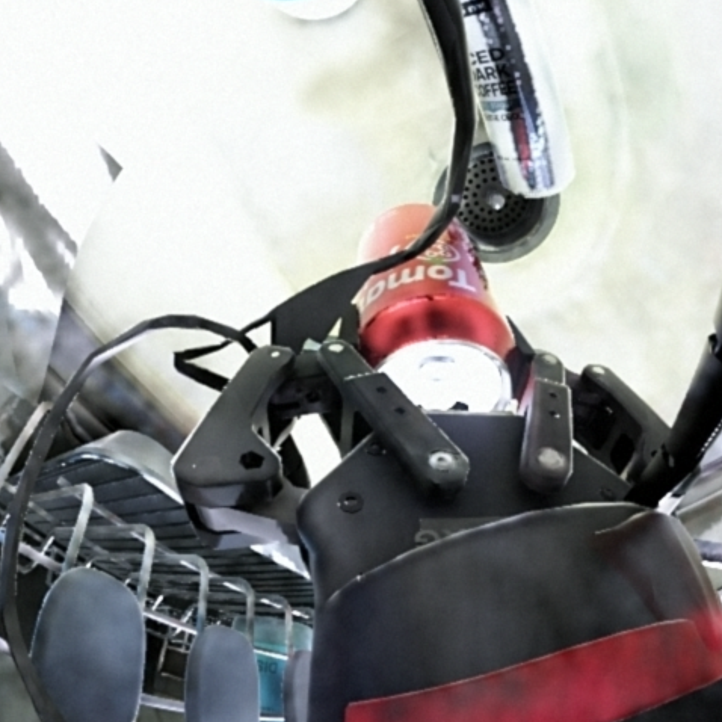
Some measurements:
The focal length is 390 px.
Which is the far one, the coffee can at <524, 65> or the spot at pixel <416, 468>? coffee can at <524, 65>
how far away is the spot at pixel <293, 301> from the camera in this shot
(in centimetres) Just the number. 14.5
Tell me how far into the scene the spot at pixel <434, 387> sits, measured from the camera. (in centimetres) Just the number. 13.3
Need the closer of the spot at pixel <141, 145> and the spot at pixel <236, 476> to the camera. spot at pixel <236, 476>
